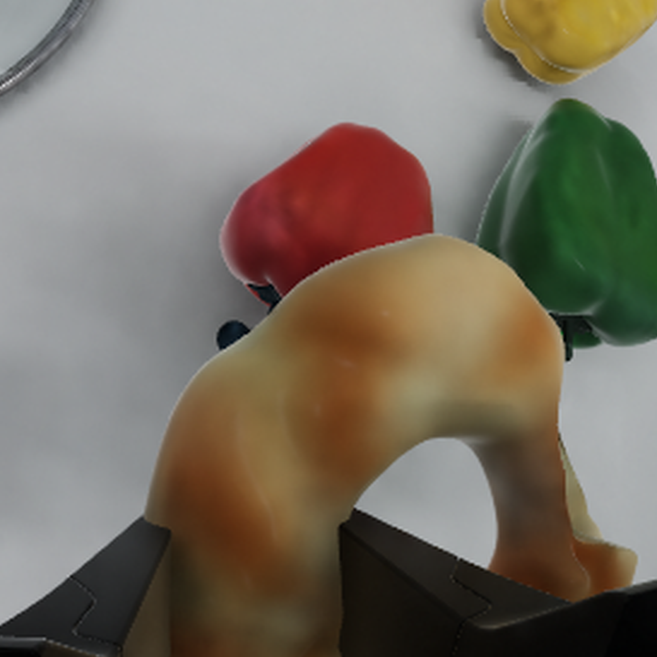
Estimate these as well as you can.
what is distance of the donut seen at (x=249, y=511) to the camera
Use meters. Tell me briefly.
That's 0.085 meters.
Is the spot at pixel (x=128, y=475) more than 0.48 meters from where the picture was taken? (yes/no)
No
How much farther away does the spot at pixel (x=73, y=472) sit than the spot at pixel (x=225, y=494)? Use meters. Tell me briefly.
About 0.112 meters.
